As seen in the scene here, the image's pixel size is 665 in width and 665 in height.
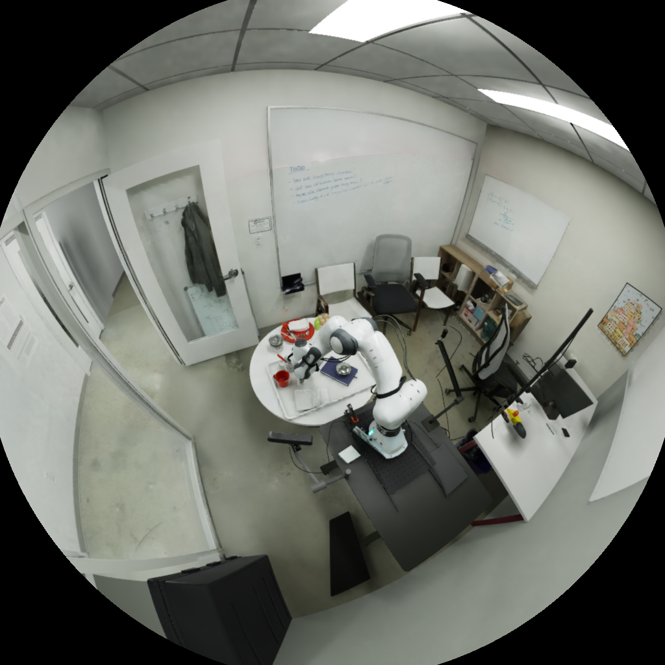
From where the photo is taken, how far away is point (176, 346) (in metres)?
2.162

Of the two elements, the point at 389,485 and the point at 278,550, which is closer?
the point at 389,485

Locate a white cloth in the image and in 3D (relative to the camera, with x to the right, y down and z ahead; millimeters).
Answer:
(303, 402), at (-175, 427, 1409)

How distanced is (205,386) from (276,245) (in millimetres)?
1615

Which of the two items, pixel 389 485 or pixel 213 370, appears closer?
pixel 389 485

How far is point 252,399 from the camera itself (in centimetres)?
220.9

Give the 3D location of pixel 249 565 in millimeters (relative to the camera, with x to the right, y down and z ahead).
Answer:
(-488, 1366, 867)

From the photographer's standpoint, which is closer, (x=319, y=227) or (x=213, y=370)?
(x=319, y=227)

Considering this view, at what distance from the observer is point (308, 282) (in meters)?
2.532

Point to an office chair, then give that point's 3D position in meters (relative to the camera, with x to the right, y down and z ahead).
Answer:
[390,257], at (0.644, -0.831, 2.522)

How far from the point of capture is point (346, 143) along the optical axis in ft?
5.265

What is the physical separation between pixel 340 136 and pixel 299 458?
226.7 cm

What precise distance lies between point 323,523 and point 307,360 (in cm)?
141.2

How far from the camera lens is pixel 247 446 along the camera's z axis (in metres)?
1.877

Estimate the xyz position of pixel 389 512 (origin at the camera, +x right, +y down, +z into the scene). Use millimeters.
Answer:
(266, 840, 884)

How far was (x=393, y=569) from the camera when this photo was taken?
1172 mm

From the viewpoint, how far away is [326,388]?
151.4 cm

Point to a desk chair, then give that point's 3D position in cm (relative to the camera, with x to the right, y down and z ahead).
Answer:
[492, 369], at (137.9, 31.6, 173.7)

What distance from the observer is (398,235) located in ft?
7.862

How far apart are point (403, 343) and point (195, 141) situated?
289.7 centimetres
